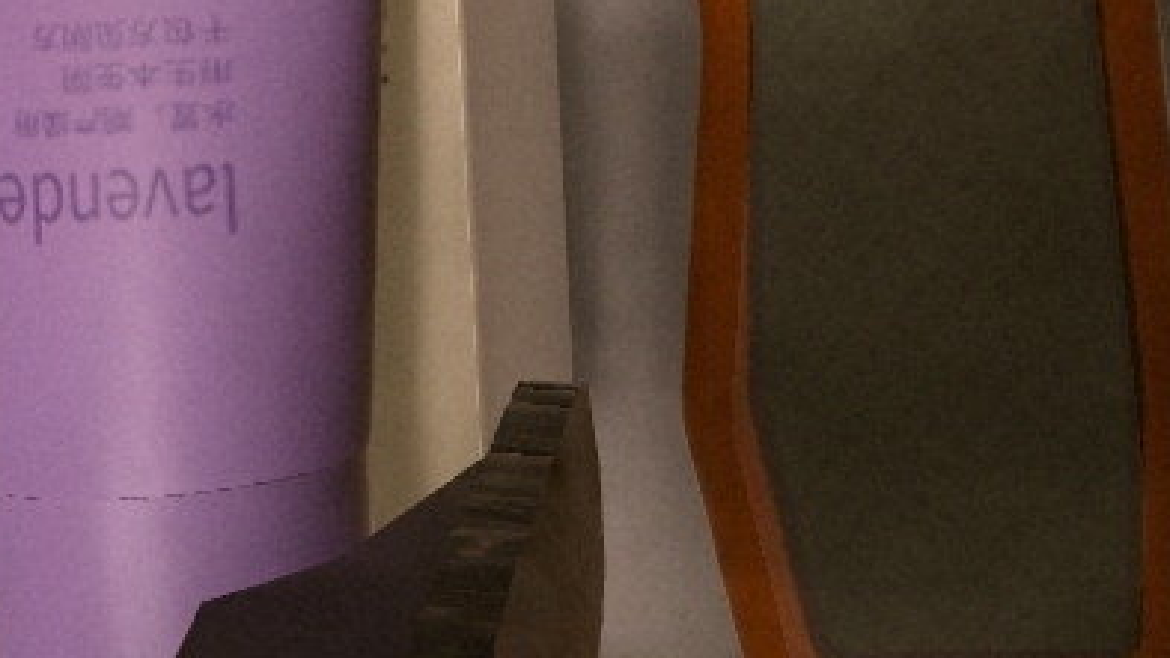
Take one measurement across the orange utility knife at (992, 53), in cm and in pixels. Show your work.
Actual size ~ 3.0 cm
Endpoints: (700, 76), (1163, 40)
Size in the image = sqrt((1163 - 700)**2 + (76 - 40)**2) = 464 px
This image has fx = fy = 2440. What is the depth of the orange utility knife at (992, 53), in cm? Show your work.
Distance from the camera = focal length * actual size / size in the image = 2440 * 3.0 / 464 = 15.8 cm
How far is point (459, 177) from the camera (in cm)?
15.1
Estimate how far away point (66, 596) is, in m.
0.13
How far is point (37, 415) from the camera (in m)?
0.13
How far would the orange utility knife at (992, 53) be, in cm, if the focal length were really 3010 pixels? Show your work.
Distance from the camera = focal length * actual size / size in the image = 3010 * 3.0 / 464 = 19.5 cm
